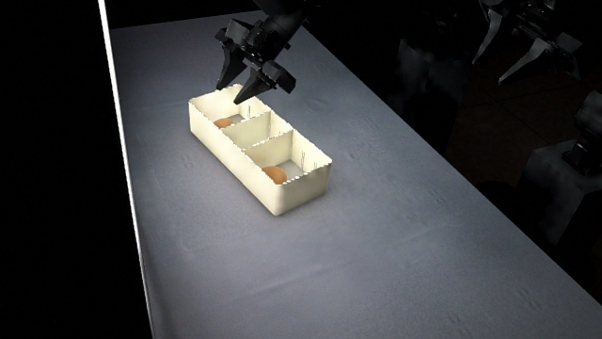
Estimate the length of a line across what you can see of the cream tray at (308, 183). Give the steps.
Physical size ~ 13.5 cm
Edge pixels: (231, 171), (283, 119)
Size in the image = sqrt((283 - 231)**2 + (171 - 119)**2) = 74 px
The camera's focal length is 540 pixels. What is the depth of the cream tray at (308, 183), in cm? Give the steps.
Distance = focal length * physical size / size in the image = 540 * 13.5 / 74 = 98.5 cm
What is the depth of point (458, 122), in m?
2.520
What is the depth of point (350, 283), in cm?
80.2
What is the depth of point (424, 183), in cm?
99.4
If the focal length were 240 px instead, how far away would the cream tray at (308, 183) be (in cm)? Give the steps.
Distance = focal length * physical size / size in the image = 240 * 13.5 / 74 = 43.8 cm
